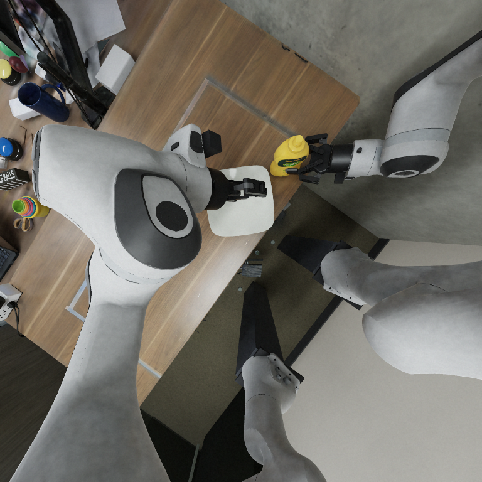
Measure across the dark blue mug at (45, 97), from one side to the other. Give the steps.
True size ≈ 11.2 cm
Edges: (38, 112), (53, 85)
Apparent size = √((53 − 38)² + (112 − 85)²) = 31 px
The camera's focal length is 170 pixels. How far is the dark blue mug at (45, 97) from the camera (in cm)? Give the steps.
Distance from the camera = focal length × true size ÷ apparent size = 170 × 11.2 ÷ 31 = 61.4 cm
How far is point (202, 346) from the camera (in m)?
1.58
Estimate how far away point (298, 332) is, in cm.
152.1
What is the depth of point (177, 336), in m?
0.66
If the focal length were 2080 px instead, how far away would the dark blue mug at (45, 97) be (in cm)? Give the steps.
Distance from the camera = focal length × true size ÷ apparent size = 2080 × 11.2 ÷ 31 = 751.5 cm
